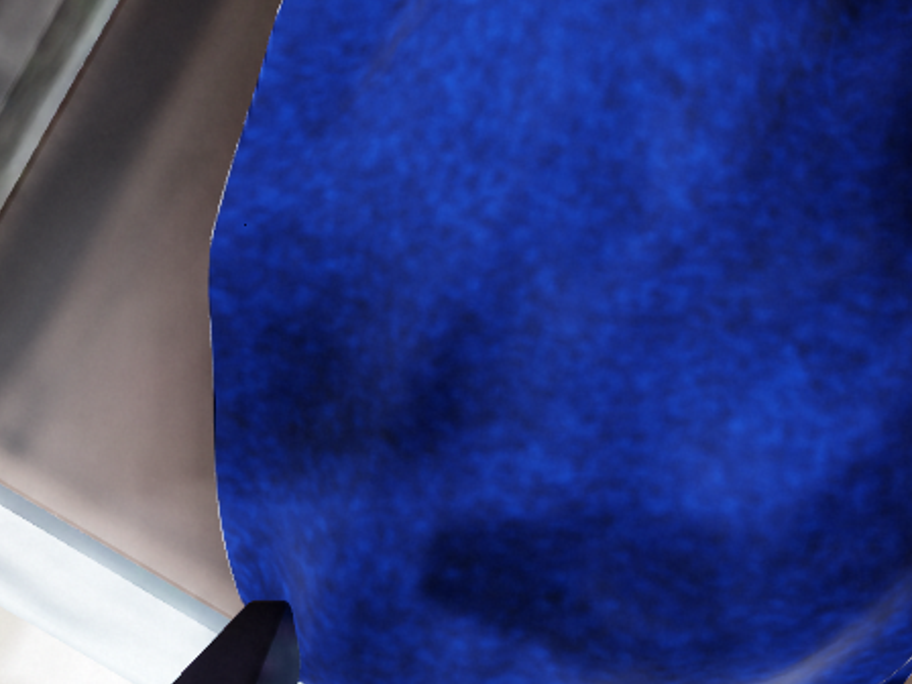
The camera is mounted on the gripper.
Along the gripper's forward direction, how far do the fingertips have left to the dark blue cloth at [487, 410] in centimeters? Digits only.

2.0

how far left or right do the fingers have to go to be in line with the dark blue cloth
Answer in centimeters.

left by 2.3

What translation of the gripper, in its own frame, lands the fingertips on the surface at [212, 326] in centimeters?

left by 5.6, up by 2.2, forward by 2.7

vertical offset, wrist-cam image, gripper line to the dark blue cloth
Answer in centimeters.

up by 1.5

